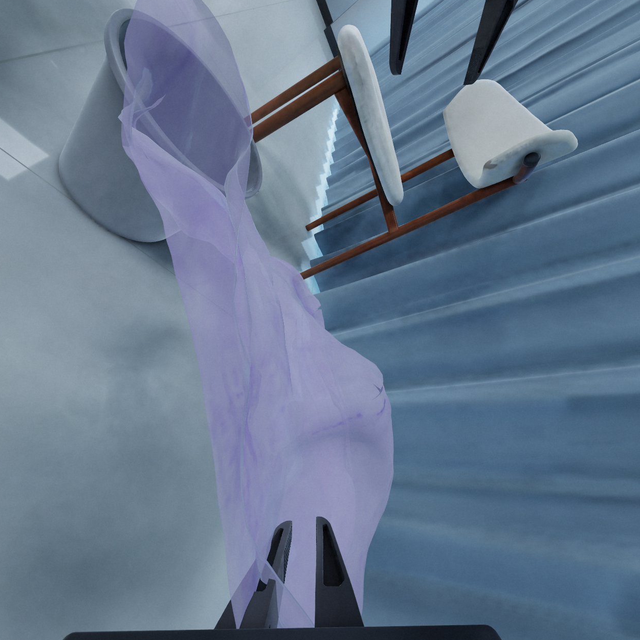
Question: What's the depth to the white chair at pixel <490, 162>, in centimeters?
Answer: I'd say 51.6 centimeters.

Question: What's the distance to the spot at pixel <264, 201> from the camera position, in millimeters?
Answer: 870 millimeters from the camera.

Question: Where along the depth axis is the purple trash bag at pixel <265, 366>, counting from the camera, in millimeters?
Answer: It's 114 millimeters away.

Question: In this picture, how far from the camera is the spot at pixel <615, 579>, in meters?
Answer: 0.298 meters from the camera.

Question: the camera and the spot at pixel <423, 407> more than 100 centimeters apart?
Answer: No

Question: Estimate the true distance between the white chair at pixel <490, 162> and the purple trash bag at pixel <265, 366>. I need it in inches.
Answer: I get 26.2 inches.

